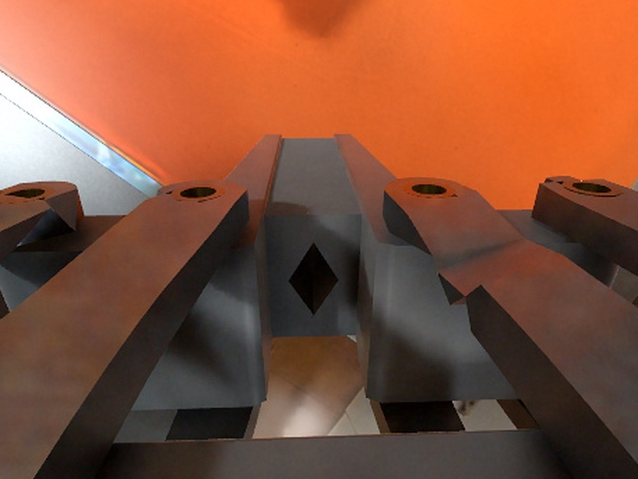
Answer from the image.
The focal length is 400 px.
**Question:** At what distance from the camera does pixel (594, 460) appear, in mm? Just the number.
**Answer:** 18

**Question:** In terms of distance from the camera, does pixel (13, 337) exceed pixel (144, 437)? (yes/no)
**Answer:** no

**Question:** is pixel (362, 175) further away than 40 millimetres from cam
(yes/no)
**Answer:** yes

**Question:** What depth would a depth sensor at the camera report for pixel (74, 157), in mm? Just the number.
**Answer:** 653

**Question:** is the camera less than 100 millimetres away from pixel (332, 252)
(yes/no)
**Answer:** yes

